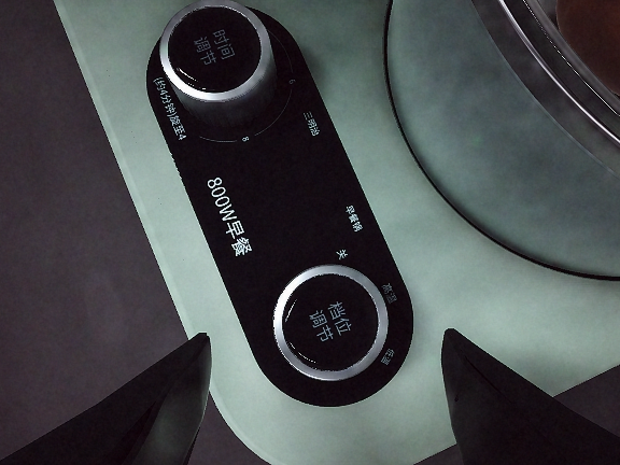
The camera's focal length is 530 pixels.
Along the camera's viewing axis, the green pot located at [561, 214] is 119 mm out.
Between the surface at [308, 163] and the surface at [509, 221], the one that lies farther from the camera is the surface at [308, 163].
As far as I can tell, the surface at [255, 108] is 167 mm from the camera.
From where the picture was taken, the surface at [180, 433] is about 104 mm away.
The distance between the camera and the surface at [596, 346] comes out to 163 mm.
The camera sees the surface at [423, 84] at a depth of 137 mm.
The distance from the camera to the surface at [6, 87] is 235 mm.
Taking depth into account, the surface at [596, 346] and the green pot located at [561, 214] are 68 mm apart.
